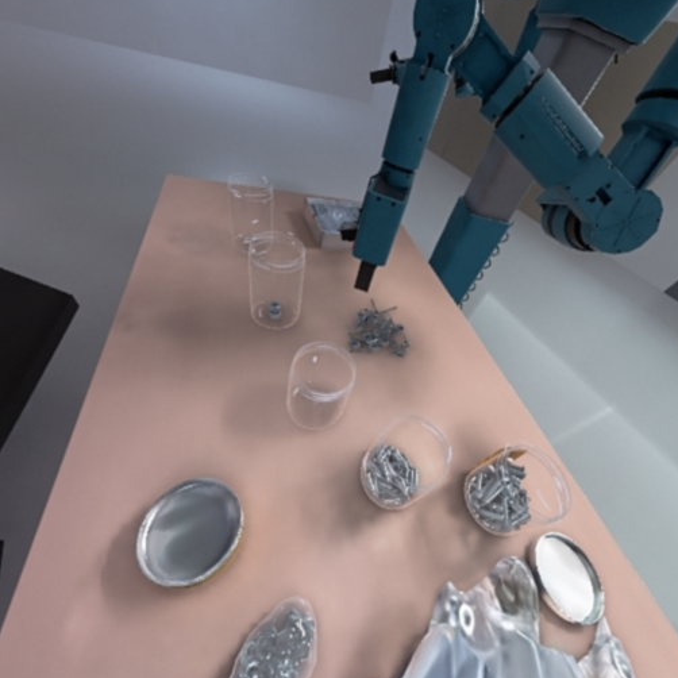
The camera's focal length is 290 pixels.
Along the viewing direction, how far away is the clear jar @ (411,434)?
Answer: ~14.3 inches
What's the z-distance of the round metal container @ (203,522) from the camera?
Answer: ~11.6 inches
What's the camera depth reading for the silver lid @ (562,584)?
Answer: ~12.4 inches
For my depth test, please say which of the spot at pixel (173,463) and the spot at pixel (207,667) is the farther object.
Answer: The spot at pixel (173,463)
Estimate the camera's range to the spot at pixel (170,254).
Answer: ~23.3 inches
Check whether the distance from the camera to the spot at pixel (297,335) is below 10 inches. Return a boolean.
Answer: False
